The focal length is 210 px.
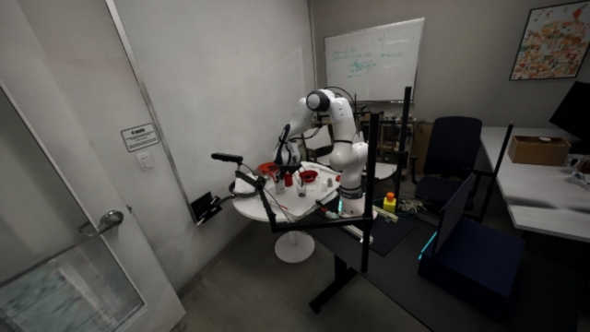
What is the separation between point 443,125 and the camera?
209.7cm

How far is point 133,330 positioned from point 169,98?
1.489 m

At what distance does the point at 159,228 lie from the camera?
4.957 feet

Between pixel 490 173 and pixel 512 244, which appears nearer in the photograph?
pixel 512 244

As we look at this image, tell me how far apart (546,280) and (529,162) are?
4.296 ft

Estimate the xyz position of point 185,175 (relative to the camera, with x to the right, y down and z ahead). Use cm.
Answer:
(-83.2, 7.4, 162.0)

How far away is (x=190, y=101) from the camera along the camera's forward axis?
1.575 m

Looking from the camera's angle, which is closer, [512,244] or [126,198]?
[512,244]

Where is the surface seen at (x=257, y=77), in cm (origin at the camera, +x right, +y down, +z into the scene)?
(-37.9, -89.4, 215.9)

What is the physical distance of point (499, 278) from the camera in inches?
28.08

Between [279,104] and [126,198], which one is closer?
[126,198]

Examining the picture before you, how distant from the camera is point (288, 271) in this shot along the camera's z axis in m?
1.875

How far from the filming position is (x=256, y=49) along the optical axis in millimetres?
2095

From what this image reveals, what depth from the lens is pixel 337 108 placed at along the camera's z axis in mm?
1028

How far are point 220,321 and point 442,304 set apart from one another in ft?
4.858

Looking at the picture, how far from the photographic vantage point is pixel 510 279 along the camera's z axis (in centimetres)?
70.4

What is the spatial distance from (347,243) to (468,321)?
504 mm
